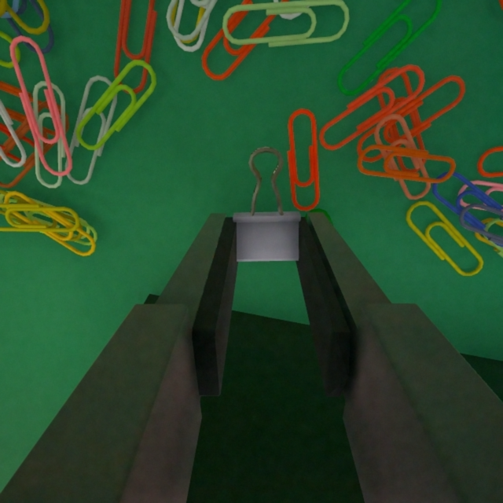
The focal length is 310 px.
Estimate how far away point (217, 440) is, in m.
0.066
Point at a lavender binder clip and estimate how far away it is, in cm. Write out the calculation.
Pixel: (258, 241)
Opposite edges: (265, 146), (267, 260)
Size in the image = sqrt((267 - 265)^2 + (260 - 146)^2) = 114 px
Actual size: about 2.7 cm
Distance = focal length * actual size / size in the image = 310 * 2.7 / 114 = 7.3 cm
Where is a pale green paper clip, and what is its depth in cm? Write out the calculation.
Pixel: (281, 5)
Opposite edges: (222, 28), (348, 19)
Size in the image = sqrt((348 - 222)^2 + (28 - 19)^2) = 126 px
Actual size: about 2.9 cm
Distance = focal length * actual size / size in the image = 310 * 2.9 / 126 = 7.1 cm
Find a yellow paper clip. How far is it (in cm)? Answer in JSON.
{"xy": [437, 251], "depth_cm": 9.5}
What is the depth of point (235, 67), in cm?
7.6
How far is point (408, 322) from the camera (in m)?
0.034
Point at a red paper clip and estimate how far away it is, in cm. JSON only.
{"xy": [372, 122], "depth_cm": 7.9}
